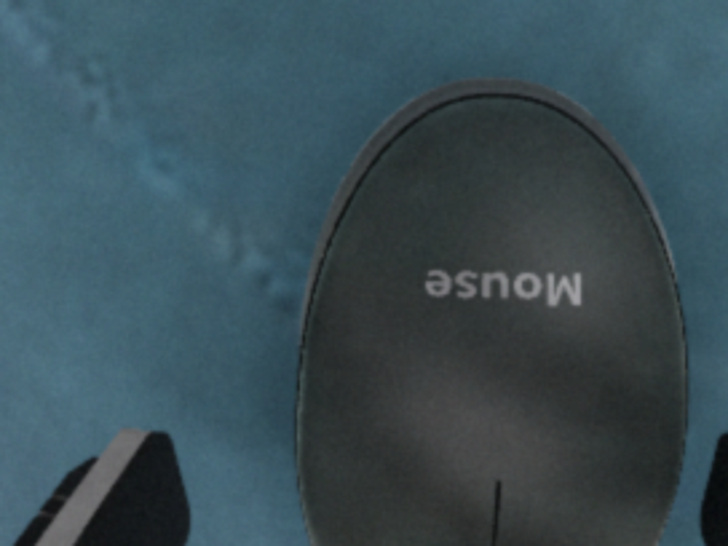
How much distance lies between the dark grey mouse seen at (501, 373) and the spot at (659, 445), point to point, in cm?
2.7 centimetres
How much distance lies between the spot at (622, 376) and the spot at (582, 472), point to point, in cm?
1.4 centimetres
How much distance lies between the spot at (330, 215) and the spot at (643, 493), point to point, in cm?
6.3 centimetres
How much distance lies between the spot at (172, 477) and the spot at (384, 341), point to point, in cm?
4.3 centimetres
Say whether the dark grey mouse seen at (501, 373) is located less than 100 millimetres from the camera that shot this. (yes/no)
yes
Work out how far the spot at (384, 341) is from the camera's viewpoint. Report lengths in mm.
83 millimetres
